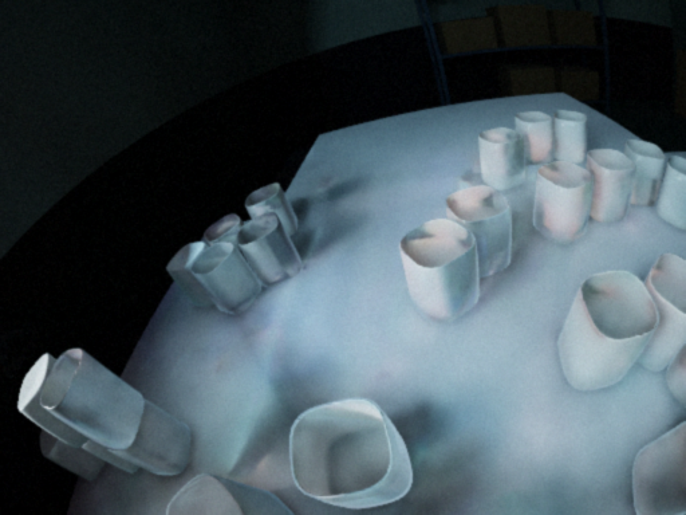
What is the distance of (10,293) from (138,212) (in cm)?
85.7

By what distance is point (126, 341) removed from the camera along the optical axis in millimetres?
1235

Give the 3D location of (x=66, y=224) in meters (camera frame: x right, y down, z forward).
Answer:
(-1.255, -0.149, 0.987)

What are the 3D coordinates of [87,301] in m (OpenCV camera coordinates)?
(-1.176, 0.201, 1.061)

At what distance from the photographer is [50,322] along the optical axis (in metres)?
0.851

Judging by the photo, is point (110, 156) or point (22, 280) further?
point (110, 156)

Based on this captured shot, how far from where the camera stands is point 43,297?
839 millimetres

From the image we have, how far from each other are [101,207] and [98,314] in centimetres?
52.8

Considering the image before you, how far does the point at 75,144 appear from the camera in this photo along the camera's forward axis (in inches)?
40.34

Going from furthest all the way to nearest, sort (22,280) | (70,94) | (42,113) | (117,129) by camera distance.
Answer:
(117,129)
(70,94)
(42,113)
(22,280)

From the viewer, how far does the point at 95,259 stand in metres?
1.136

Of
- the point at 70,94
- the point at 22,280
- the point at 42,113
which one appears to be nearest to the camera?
the point at 22,280

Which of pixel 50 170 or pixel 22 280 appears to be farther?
pixel 50 170

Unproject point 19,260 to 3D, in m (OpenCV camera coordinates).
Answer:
(-1.307, 0.014, 0.742)

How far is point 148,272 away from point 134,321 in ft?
0.925

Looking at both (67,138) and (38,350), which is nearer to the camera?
(38,350)

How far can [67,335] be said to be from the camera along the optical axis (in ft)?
3.029

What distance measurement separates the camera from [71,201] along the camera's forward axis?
1.018m

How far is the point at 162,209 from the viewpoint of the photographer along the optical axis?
1607mm

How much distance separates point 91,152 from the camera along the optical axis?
44.24 inches

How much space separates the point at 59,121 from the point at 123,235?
703 millimetres

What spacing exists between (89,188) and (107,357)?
82.3 centimetres

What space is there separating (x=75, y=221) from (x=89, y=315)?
1.442ft
